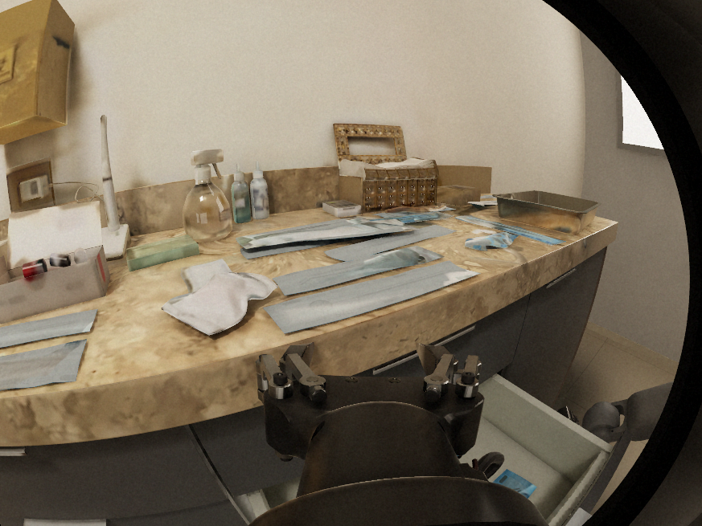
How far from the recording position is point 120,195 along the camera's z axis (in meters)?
0.503

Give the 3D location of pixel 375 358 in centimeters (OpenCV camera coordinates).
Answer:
(2.2, 8.7, 26.8)

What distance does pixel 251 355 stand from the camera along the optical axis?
0.205 meters

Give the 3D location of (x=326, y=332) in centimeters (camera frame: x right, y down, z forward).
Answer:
(-1.9, 5.4, 23.3)

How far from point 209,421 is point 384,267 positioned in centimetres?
24.5

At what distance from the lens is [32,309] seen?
0.215 m

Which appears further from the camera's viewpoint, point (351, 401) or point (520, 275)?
point (520, 275)

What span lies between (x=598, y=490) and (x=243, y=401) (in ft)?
1.399

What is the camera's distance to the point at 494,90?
0.969 metres

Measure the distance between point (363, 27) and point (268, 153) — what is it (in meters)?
0.449

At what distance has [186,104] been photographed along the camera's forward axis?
1.774ft

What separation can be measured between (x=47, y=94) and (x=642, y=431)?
1.293 m

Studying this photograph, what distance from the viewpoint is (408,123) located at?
83.2cm

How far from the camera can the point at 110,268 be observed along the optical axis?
1.193 feet

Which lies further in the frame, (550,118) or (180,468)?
(550,118)

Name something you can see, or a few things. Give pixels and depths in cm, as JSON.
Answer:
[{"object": "grey pouch", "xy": [357, 268], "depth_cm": 34.7}, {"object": "clear spray bottle", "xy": [215, 225], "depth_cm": 47.0}, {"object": "drawer", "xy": [215, 520], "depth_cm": 26.5}, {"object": "open carton", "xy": [43, 261], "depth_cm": 23.0}, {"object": "teal dropper bottle", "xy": [244, 199], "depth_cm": 59.2}]

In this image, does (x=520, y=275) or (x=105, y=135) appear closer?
(x=520, y=275)

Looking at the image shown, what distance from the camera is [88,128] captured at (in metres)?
0.440
